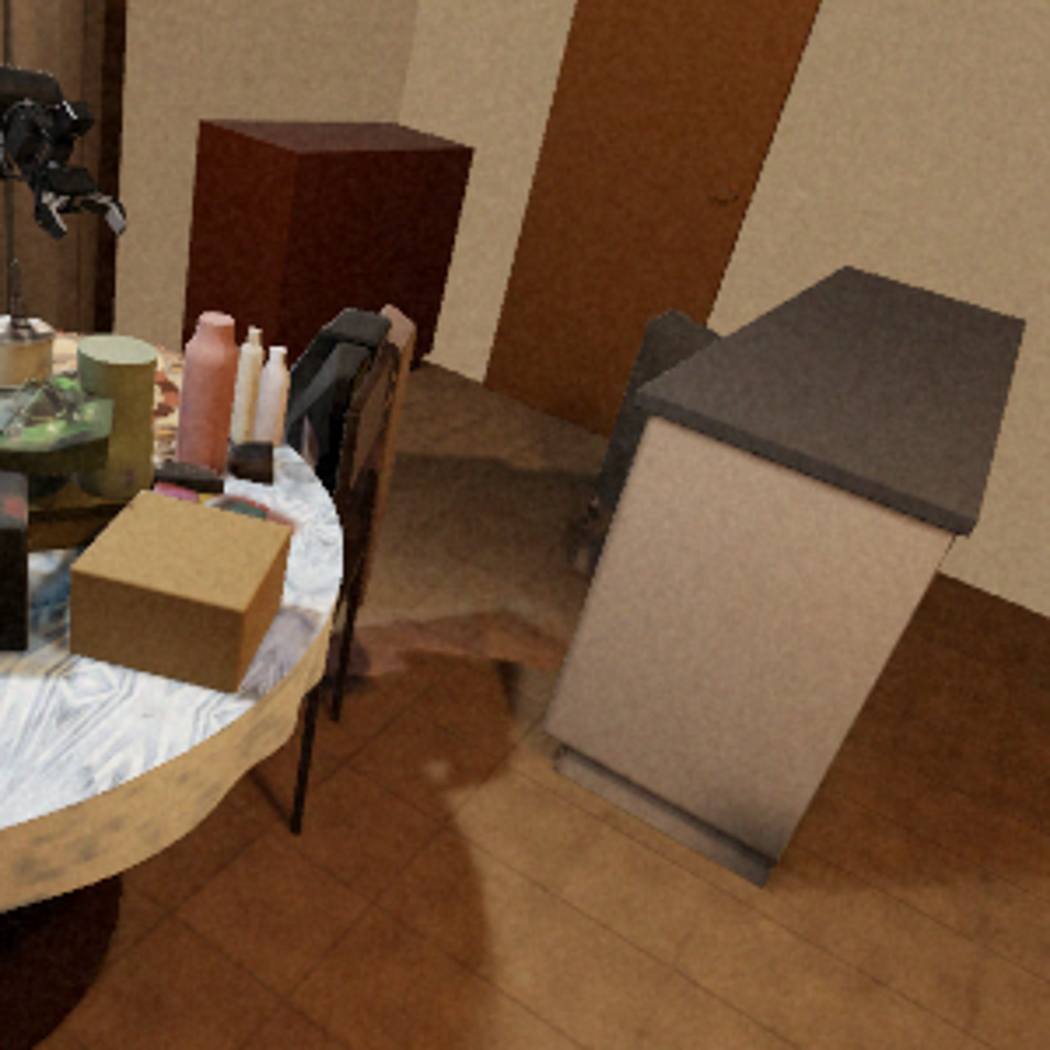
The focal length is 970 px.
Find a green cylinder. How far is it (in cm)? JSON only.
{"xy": [131, 379], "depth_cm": 109.0}
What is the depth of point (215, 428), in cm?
133.5
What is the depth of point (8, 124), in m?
1.550
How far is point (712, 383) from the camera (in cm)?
183.3
